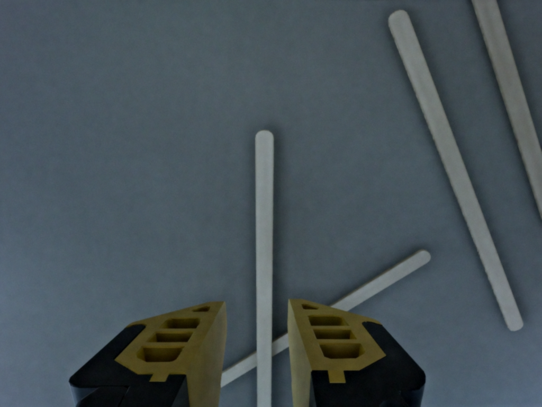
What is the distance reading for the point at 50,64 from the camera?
5.63 inches

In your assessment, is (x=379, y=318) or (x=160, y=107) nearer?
(x=160, y=107)

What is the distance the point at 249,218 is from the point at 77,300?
8.1 cm

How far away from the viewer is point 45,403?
8.10 inches

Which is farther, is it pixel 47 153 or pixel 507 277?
pixel 507 277

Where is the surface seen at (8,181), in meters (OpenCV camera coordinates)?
(-0.096, -0.008, 0.160)

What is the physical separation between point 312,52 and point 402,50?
28 mm

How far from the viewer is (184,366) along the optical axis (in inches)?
4.02

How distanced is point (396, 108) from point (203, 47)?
0.067 metres

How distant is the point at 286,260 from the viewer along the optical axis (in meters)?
0.174

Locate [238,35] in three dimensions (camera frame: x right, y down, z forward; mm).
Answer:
(-10, -53, 140)

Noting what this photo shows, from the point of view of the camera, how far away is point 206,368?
0.123 metres

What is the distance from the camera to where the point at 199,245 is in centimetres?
17.1

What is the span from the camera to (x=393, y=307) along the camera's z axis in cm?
18.4

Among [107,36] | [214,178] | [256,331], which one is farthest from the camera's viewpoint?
[256,331]

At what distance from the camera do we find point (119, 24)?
13.8 cm

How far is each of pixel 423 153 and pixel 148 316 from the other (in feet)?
0.420

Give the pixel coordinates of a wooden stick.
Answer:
[264,262]
